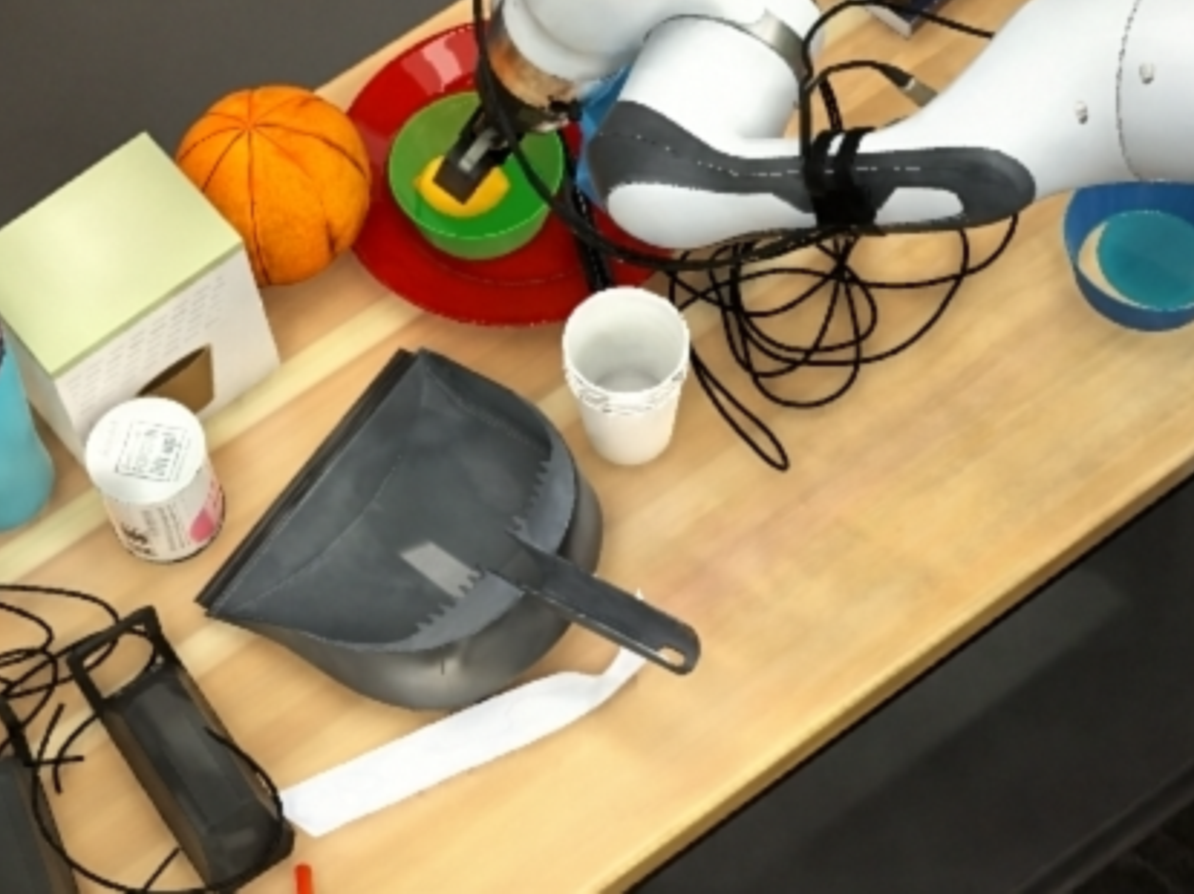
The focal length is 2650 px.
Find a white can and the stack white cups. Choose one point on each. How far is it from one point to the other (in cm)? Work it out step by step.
White can: pixel (157, 506), depth: about 166.1 cm
Stack white cups: pixel (633, 359), depth: about 172.8 cm
Offset in the image plane: about 31.7 cm
Depth offset = 172.8 - 166.1 = 6.7 cm
Straight-line distance = sqrt(offset in the image plane^2 + depth offset^2) = sqrt(31.7^2 + 6.7^2) = 32.4 cm
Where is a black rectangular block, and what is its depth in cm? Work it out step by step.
Location: (165, 707)
Edge pixels: (134, 775), (221, 721)
Apparent size = sqrt((221 - 134)^2 + (775 - 721)^2) = 102 px
Physical size: about 6.2 cm
Depth = focal length * physical size / apparent size = 2650 * 6.2 / 102 = 161.1 cm
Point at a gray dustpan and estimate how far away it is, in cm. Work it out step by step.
Location: (488, 540)
Edge pixels: (386, 703), (579, 467)
Apparent size = sqrt((579 - 386)^2 + (703 - 467)^2) = 305 px
Physical size: about 18.9 cm
Depth = focal length * physical size / apparent size = 2650 * 18.9 / 305 = 164.2 cm
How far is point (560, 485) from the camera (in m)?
1.65
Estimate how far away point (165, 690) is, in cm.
161.1
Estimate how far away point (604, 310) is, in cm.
168.4
